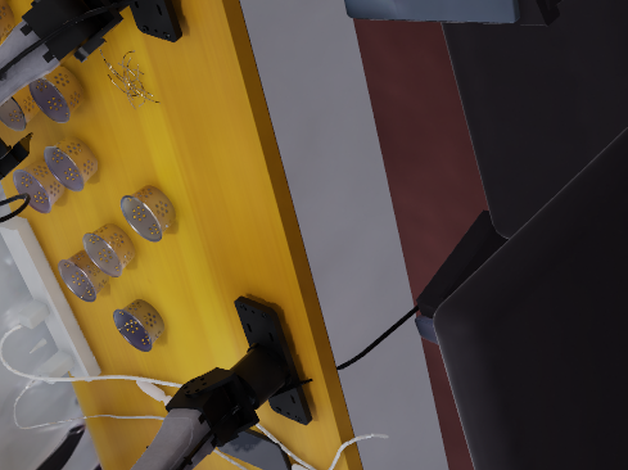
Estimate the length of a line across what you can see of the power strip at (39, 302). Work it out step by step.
True size ≈ 7.2 cm
Edge pixels: (18, 313), (62, 292)
Apparent size = sqrt((62 - 18)^2 + (313 - 292)^2) = 49 px
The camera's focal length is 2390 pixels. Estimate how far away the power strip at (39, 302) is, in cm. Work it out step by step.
Depth = focal length * true size / apparent size = 2390 * 7.2 / 49 = 351.2 cm
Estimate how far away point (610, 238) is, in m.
2.425
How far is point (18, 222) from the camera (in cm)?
342.0
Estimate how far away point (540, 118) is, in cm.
292.2
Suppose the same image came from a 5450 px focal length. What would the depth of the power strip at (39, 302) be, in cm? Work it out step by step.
Depth = focal length * true size / apparent size = 5450 * 7.2 / 49 = 800.8 cm
